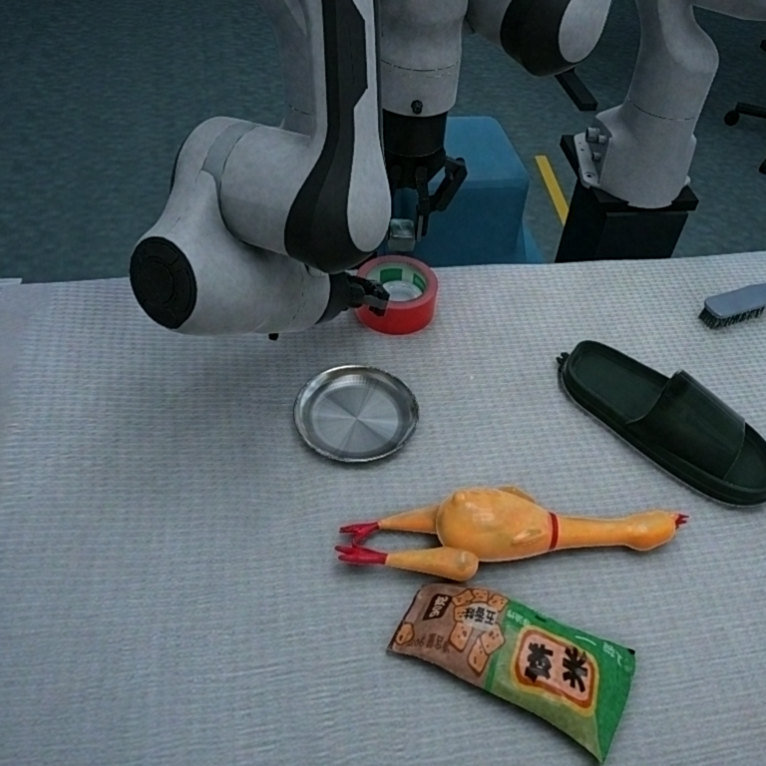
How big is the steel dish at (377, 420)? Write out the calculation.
Actual span ≈ 13.7 cm
Edge pixels: (293, 413), (419, 413)
Span in the image = 419 - 293 = 126 px
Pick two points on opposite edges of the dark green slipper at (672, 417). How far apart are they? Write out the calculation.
Actual span ≈ 10.2 cm
Edge pixels: (643, 455), (700, 382)
Span in the image = sqrt((700 - 643)^2 + (455 - 382)^2) = 93 px
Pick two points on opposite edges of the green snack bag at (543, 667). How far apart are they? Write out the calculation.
Actual span ≈ 20.1 cm
Edge pixels: (414, 598), (623, 710)
Span in the image = sqrt((623 - 414)^2 + (710 - 598)^2) = 237 px
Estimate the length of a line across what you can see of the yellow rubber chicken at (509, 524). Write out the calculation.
Actual span ≈ 7.1 cm
Edge pixels: (504, 486), (515, 558)
Span in the image = sqrt((515 - 504)^2 + (558 - 486)^2) = 73 px
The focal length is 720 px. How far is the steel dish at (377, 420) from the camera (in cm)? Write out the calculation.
Depth = focal length * actual span / span in the image = 720 * 13.7 / 126 = 78.3 cm
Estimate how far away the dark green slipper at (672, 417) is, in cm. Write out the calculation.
Depth = focal length * actual span / span in the image = 720 * 10.2 / 93 = 79.0 cm
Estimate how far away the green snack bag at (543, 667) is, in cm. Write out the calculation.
Depth = focal length * actual span / span in the image = 720 * 20.1 / 237 = 61.1 cm
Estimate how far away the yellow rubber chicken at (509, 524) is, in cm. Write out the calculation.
Depth = focal length * actual span / span in the image = 720 * 7.1 / 73 = 70.0 cm
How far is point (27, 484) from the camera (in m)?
0.706
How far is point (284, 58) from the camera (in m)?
0.908
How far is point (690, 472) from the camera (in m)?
0.775
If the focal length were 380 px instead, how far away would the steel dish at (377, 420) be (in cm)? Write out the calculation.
Depth = focal length * actual span / span in the image = 380 * 13.7 / 126 = 41.3 cm
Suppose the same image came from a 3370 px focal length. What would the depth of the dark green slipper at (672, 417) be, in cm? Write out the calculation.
Depth = focal length * actual span / span in the image = 3370 * 10.2 / 93 = 369.6 cm
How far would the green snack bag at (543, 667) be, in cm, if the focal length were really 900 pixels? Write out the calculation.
Depth = focal length * actual span / span in the image = 900 * 20.1 / 237 = 76.3 cm
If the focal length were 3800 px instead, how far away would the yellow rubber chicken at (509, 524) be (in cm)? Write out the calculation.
Depth = focal length * actual span / span in the image = 3800 * 7.1 / 73 = 369.6 cm
